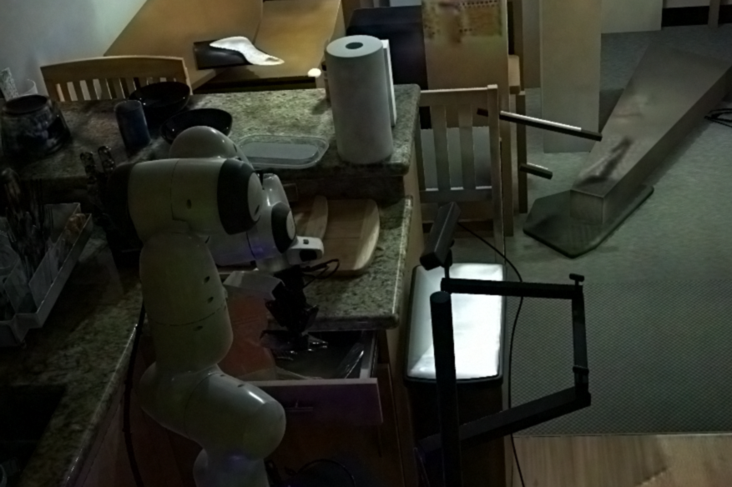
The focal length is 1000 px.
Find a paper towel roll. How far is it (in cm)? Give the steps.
Pixel: (349, 107)
Edges: (351, 35), (368, 163)
Span in pixels = √((368 − 351)² + (163 − 35)²) = 129 px
True span ≈ 30.5 cm
Distance from the camera = focal length × true span ÷ span in pixels = 1000 × 30.5 ÷ 129 = 236.4 cm
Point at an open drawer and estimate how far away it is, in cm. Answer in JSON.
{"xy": [316, 404], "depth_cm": 208.0}
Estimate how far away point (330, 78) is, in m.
2.378
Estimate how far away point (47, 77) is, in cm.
297.8
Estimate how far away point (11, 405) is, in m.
2.080
